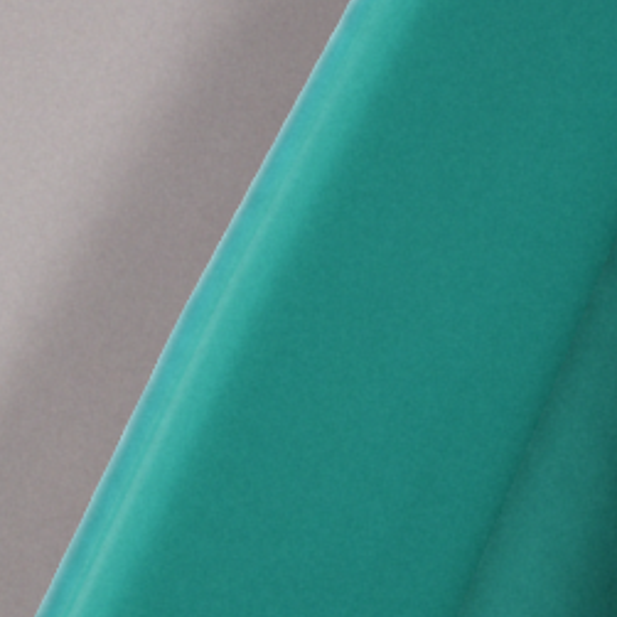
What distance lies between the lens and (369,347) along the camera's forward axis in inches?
15.52

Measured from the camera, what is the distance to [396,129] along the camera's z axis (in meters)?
0.370

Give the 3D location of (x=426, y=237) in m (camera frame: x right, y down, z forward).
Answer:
(0.022, -0.013, 0.403)

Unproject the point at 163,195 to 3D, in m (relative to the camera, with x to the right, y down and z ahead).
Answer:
(-0.036, -0.028, 0.527)

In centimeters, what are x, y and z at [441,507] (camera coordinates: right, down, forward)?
(2.9, 4.3, 45.5)

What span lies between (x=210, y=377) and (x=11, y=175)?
0.683 feet

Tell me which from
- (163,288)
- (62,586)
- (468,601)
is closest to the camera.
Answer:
(62,586)

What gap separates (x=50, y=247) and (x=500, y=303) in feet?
0.421

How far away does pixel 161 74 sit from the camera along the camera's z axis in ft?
1.763

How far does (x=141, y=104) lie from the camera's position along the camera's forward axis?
0.536m

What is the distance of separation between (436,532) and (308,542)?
66 millimetres

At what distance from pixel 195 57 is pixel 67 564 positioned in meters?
0.230

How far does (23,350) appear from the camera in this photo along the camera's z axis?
520mm

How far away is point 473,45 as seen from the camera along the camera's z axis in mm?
391

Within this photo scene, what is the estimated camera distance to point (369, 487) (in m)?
0.418

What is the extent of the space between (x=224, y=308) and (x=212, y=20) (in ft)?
0.692

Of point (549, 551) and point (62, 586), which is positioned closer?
point (62, 586)

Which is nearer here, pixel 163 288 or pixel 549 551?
pixel 549 551

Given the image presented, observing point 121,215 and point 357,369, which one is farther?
point 121,215

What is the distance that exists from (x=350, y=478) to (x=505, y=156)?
0.075 m

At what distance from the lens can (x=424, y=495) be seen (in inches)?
17.51

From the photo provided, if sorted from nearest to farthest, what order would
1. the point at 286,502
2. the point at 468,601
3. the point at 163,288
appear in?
the point at 286,502
the point at 468,601
the point at 163,288

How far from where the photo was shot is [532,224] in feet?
1.503
